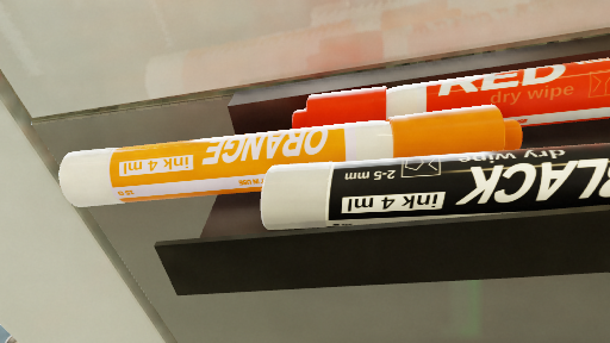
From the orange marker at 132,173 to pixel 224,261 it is 4.9 centimetres.
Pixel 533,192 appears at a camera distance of 9.2 centimetres.
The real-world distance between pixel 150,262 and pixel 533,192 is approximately 19.2 centimetres.
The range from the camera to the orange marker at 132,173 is 13.3 centimetres.
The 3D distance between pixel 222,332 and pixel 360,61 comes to 18.3 centimetres.
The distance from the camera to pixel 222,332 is 26.3 centimetres.
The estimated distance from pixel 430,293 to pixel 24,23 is 20.4 centimetres.
